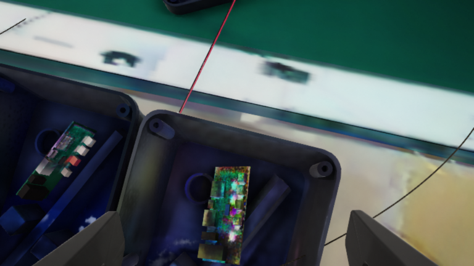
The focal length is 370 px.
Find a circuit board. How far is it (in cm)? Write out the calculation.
Location: (232, 195)
Edge pixels: (218, 262), (230, 167)
Size in pixels = √((230 − 218)² + (262 − 167)²) = 96 px
True size ≈ 7.8 cm
Depth = focal length × true size / size in pixels = 370 × 7.8 / 96 = 30.1 cm
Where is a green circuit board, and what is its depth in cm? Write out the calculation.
Location: (46, 170)
Edge pixels: (30, 200), (87, 126)
Size in pixels = √((87 − 30)² + (200 − 126)²) = 93 px
True size ≈ 7.8 cm
Depth = focal length × true size / size in pixels = 370 × 7.8 / 93 = 31.0 cm
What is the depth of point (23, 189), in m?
0.307
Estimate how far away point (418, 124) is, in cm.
32.1
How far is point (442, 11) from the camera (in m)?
0.335
